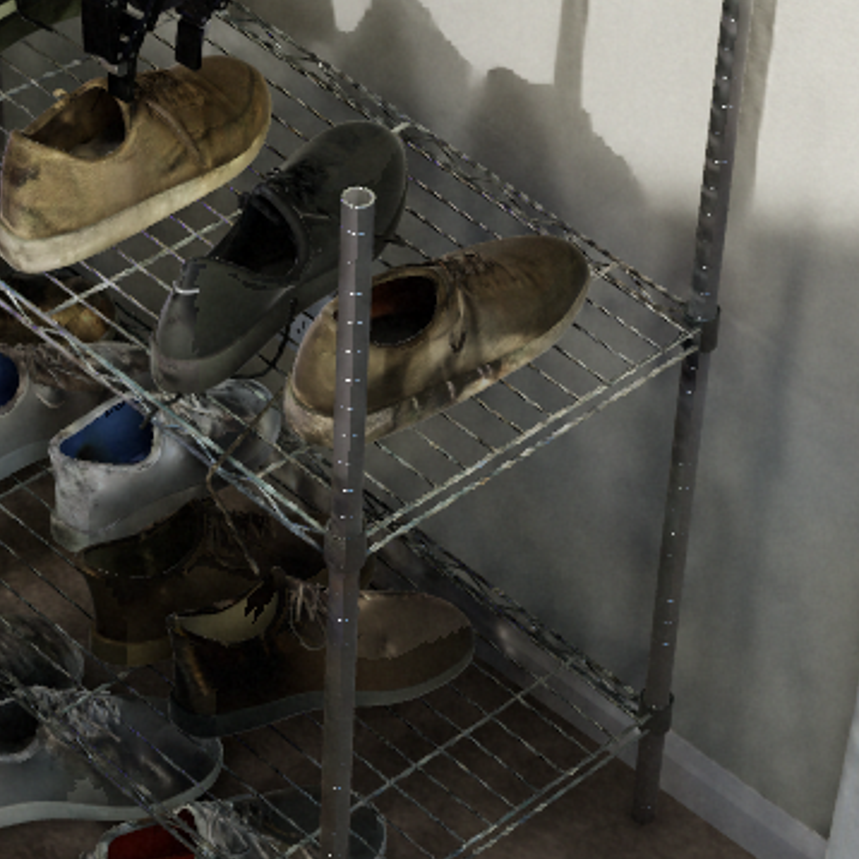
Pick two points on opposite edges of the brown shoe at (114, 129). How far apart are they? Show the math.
Physical size ≈ 12.2 cm
Endpoints: (89, 79), (159, 220)
Size in pixels = √((159 - 89)² + (220 - 79)²) = 157 px
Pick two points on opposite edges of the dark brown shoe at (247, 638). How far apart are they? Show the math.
Physical size ≈ 11.6 cm
Endpoints: (246, 590), (250, 728)
Size in pixels = √((250 - 246)² + (728 - 590)²) = 138 px
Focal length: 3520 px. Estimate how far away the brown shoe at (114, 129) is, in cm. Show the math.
Distance from the camera = focal length × physical size / size in pixels = 3520 × 12.2 / 157 = 273.5 cm
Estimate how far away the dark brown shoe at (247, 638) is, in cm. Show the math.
Distance from the camera = focal length × physical size / size in pixels = 3520 × 11.6 / 138 = 295.9 cm
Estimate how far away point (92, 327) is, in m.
3.26
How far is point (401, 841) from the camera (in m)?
3.07
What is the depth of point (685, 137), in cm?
274.8
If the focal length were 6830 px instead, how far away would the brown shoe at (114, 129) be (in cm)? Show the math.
Distance from the camera = focal length × physical size / size in pixels = 6830 × 12.2 / 157 = 530.7 cm
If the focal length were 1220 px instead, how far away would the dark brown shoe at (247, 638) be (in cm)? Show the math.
Distance from the camera = focal length × physical size / size in pixels = 1220 × 11.6 / 138 = 102.6 cm
